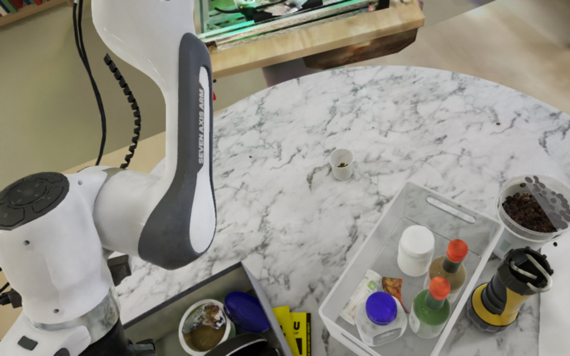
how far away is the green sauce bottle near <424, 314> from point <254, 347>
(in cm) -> Looks like 27 cm.
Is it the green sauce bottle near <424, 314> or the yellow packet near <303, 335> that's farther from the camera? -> I think the yellow packet.
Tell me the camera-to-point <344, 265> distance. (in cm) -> Its depth is about 70 cm.
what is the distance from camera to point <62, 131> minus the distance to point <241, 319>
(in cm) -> It's 149 cm deeper.
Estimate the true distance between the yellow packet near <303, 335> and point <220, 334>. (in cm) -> I'd say 13 cm.
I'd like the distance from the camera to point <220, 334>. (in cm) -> It's about 63 cm away.
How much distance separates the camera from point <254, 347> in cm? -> Maybe 63 cm.
